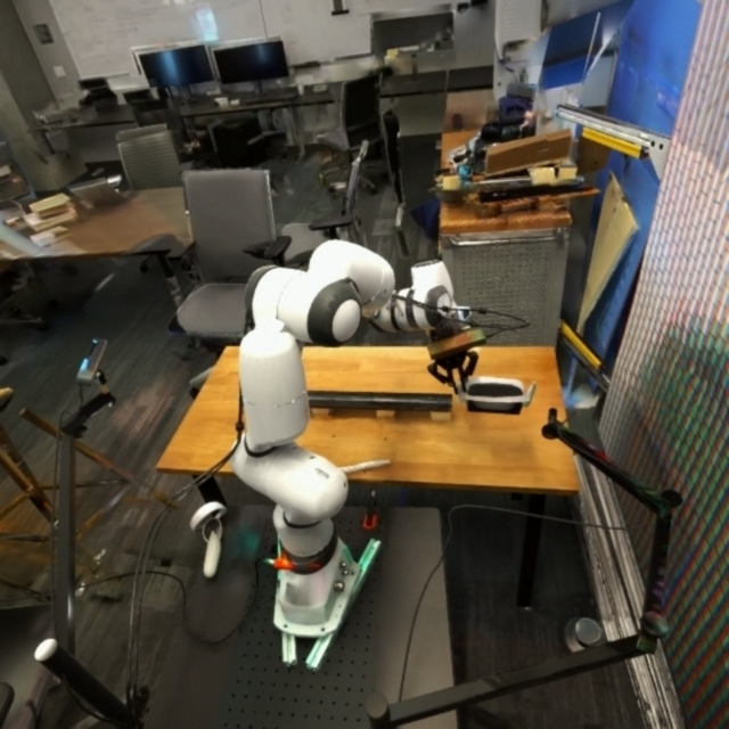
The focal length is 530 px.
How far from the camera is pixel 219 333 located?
2.537 meters

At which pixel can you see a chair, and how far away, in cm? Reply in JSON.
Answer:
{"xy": [215, 223], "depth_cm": 281.0}

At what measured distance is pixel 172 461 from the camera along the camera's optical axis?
1.597m

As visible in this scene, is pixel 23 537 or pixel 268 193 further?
pixel 268 193

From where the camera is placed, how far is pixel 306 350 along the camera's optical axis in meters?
1.959

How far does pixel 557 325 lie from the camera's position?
7.704ft

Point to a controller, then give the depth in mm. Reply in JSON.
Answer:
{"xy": [212, 559], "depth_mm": 1276}

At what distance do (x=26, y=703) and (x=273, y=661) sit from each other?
0.670 metres

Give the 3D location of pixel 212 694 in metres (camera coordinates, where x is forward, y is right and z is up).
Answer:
(1.079, -0.310, -0.673)

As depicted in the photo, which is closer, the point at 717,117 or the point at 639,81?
the point at 717,117

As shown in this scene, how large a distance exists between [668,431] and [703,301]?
1.381 feet

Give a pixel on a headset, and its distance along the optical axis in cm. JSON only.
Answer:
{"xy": [477, 399], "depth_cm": 132.7}

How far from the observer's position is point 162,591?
207.2cm

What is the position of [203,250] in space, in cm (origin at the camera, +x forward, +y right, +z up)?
(287.1, -87.6, 62.2)

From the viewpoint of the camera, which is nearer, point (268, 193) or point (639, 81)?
point (639, 81)

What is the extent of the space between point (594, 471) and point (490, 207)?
1155 mm

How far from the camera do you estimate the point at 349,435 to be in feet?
5.226

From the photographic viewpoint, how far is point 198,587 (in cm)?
126.8

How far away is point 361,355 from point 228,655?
1.040 metres

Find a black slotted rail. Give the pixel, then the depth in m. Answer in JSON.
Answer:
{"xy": [391, 400], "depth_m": 1.619}

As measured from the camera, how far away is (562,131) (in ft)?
7.354
